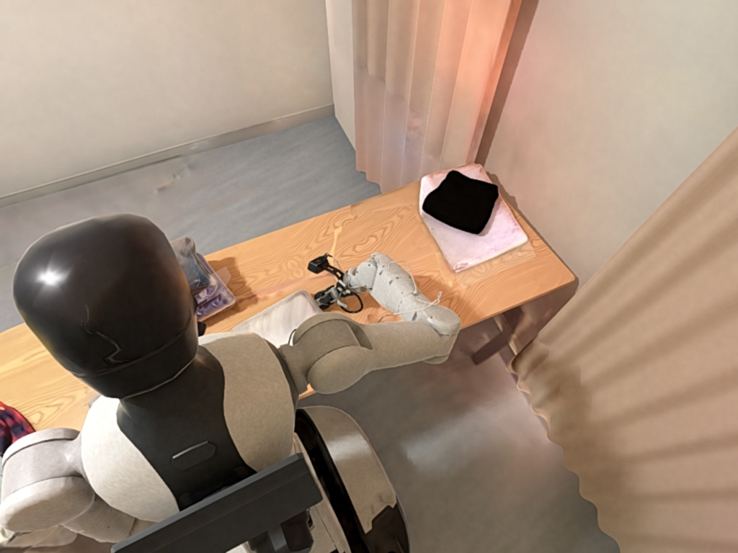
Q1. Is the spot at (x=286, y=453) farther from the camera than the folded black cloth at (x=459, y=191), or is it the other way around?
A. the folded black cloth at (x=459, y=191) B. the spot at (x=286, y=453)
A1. A

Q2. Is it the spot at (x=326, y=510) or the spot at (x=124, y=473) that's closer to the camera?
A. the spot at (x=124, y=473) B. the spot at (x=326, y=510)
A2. A

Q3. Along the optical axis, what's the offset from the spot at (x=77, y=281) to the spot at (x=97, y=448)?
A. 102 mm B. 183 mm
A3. B

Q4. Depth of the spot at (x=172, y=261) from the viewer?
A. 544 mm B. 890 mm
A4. A

